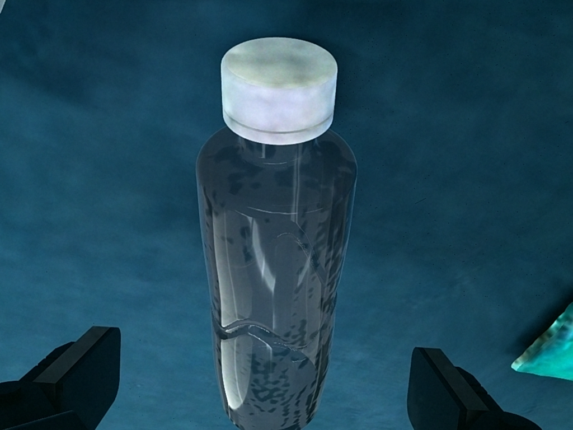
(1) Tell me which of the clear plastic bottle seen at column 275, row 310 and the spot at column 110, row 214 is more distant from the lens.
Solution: I'd go with the spot at column 110, row 214.
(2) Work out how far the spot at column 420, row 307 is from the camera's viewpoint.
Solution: Around 0.245 meters.
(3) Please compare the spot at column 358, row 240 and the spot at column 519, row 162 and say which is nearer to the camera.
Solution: The closer one is the spot at column 519, row 162.
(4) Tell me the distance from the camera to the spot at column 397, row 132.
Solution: I'd say 0.175 meters.
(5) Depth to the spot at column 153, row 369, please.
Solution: Depth: 0.296 meters.
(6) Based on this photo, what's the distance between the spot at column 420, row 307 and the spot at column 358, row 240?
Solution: They're about 0.059 meters apart.
